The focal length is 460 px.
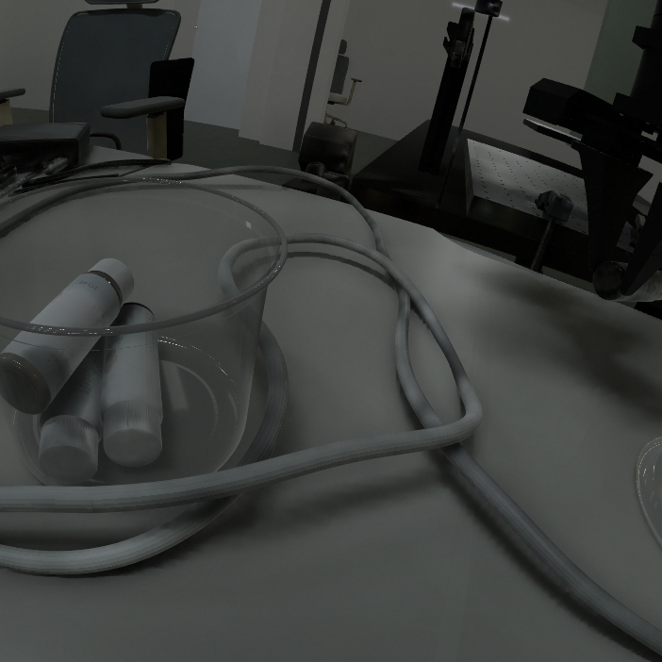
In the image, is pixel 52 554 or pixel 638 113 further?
pixel 638 113

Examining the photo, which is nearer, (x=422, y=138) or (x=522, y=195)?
(x=522, y=195)

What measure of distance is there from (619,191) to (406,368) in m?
0.16

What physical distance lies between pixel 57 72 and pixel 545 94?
5.352 ft

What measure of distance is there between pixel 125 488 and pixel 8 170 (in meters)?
0.41

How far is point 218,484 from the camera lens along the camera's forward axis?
0.385 ft

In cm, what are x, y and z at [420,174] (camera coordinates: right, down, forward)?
(12.4, -21.8, 60.7)

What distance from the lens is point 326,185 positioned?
0.46 metres

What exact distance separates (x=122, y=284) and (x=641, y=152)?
27.3 centimetres

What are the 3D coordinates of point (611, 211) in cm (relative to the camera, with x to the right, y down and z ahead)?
(16.0, -6.8, 22.2)

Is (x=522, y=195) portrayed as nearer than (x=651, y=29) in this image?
No

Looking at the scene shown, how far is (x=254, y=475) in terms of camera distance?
0.12 m

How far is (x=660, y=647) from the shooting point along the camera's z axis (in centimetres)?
10.2

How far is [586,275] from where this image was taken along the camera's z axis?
0.47 meters

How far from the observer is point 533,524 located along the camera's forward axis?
0.450ft

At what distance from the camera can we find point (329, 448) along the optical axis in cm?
13.4

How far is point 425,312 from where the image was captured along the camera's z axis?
278 millimetres
